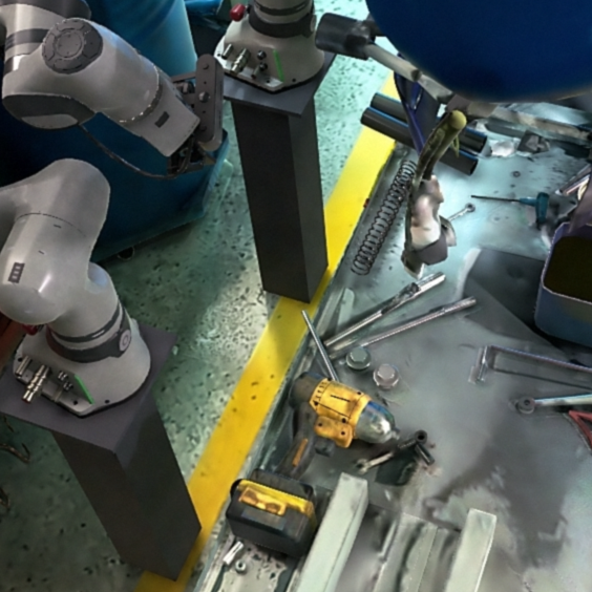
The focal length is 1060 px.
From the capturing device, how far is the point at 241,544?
154.6cm

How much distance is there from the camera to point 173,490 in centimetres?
212.1

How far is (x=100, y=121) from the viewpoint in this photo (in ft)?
7.840

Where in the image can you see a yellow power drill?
(265, 518)

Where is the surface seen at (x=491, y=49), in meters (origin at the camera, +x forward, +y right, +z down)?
(0.974, 0.182, -0.229)

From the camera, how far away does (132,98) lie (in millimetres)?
1274

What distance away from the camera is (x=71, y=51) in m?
1.198

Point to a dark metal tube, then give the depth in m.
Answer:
(379, 123), 1.961 m

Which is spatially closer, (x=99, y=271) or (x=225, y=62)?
(x=99, y=271)

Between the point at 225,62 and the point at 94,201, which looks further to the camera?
the point at 225,62

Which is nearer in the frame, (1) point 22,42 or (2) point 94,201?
(1) point 22,42

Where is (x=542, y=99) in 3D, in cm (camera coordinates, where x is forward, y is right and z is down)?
(102.1, 24.0, -19.2)

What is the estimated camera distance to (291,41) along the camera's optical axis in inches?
79.29

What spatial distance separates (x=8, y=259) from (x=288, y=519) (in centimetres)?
52.3

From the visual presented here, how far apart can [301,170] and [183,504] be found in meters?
0.756

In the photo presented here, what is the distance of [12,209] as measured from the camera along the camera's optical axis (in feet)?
4.751

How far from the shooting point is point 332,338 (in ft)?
5.701

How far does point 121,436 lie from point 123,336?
0.168 metres

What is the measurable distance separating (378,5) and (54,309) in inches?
23.88

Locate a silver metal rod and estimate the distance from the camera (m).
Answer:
[333,356], 1.720 m
